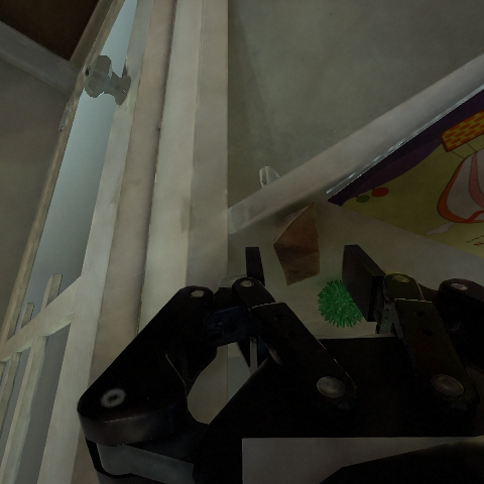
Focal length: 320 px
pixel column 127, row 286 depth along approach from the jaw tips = 1 centimetre
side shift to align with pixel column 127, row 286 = left 10 centimetres
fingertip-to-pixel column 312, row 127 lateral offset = right 8 centimetres
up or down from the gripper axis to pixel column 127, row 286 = down
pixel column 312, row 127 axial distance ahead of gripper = 37 centimetres
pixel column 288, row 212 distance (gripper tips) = 3 centimetres
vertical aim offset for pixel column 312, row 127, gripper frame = up 6 centimetres
